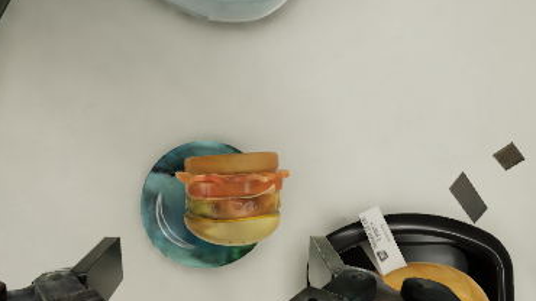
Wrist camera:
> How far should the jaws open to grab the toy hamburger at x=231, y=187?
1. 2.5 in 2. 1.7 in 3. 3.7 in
1.
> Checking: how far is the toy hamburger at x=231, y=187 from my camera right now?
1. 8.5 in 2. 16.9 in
1.
